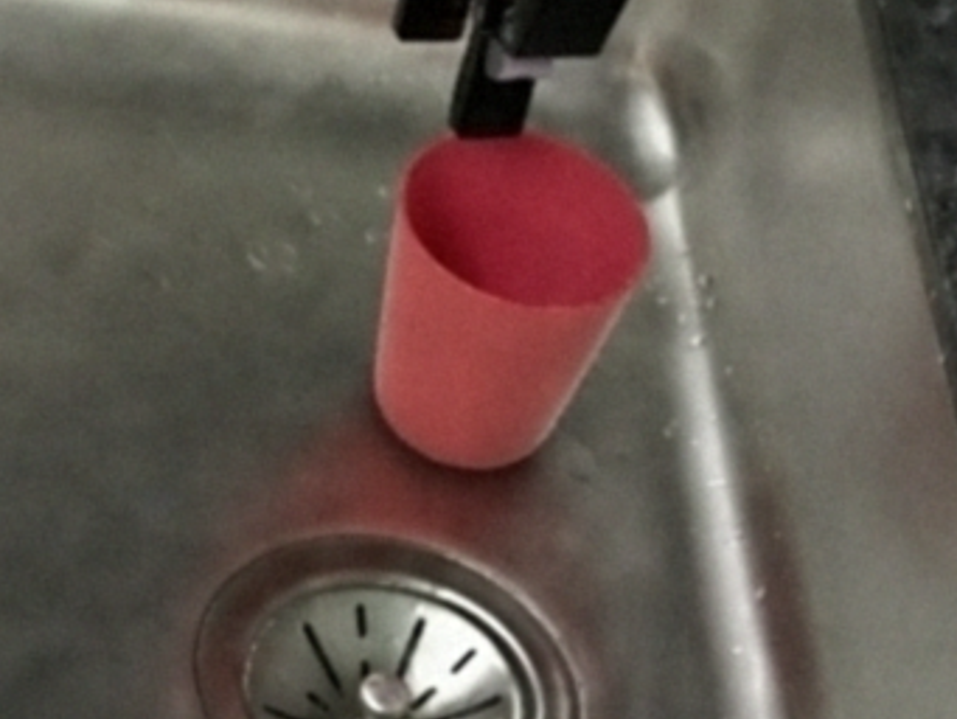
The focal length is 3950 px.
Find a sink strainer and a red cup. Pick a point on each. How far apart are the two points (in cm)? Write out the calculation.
Sink strainer: at (425, 714), depth ≈ 117.1 cm
Red cup: at (486, 240), depth ≈ 122.7 cm
Difference across the image ≈ 14.3 cm
Depth difference = 122.7 - 117.1 = 5.6 cm
Total distance = √(difference across the image² + depth difference²) = √(14.3² + 5.6²) = 15.4 cm
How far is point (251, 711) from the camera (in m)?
1.132
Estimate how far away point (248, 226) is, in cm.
126.5
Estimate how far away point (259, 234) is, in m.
1.264
